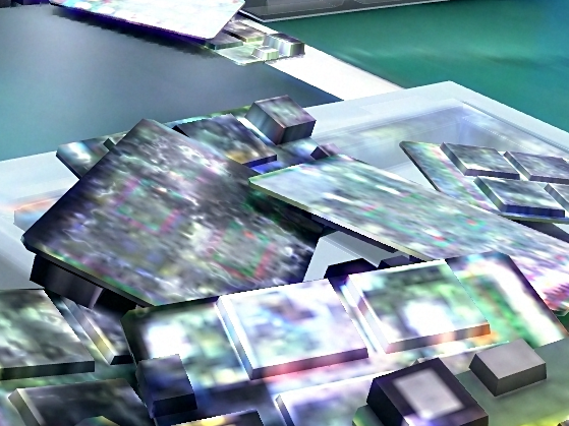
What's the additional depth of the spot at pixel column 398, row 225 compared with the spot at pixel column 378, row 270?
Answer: 3.2 centimetres.
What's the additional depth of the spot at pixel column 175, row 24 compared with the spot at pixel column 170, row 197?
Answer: 21.4 centimetres.
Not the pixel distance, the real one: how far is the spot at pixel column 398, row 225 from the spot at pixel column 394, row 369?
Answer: 5.1 centimetres.
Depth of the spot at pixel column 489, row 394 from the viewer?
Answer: 14.5 centimetres.
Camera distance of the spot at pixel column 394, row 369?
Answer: 15.4 centimetres.
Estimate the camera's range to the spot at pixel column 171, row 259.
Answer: 17.5 centimetres.
